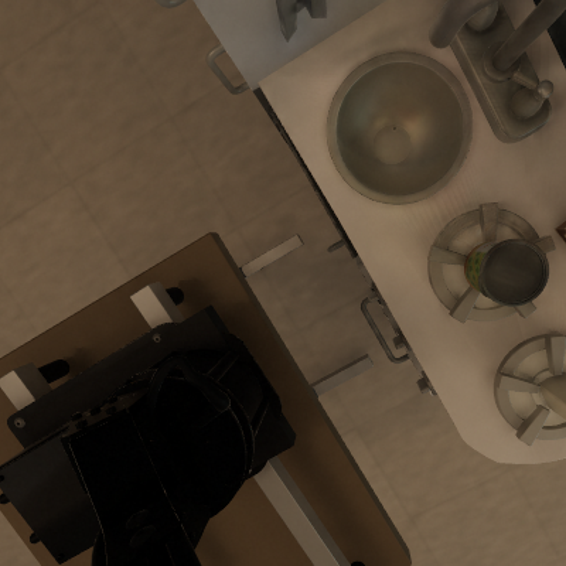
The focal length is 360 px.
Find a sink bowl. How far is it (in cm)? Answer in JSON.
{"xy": [392, 104], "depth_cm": 44.7}
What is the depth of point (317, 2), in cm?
30.8
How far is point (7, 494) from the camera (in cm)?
26.8
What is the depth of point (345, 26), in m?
0.394
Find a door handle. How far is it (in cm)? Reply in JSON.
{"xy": [211, 62], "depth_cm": 40.8}
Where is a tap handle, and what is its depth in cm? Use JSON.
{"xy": [539, 91], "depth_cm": 34.1}
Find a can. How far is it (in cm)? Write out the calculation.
Pixel: (488, 265)
Edges: (506, 240), (506, 305)
Apparent span = 305 - 240 = 65 px
Actual span ≈ 6.2 cm
Distance from the camera = focal length · actual span / apparent span = 360 · 6.2 / 65 = 34.3 cm
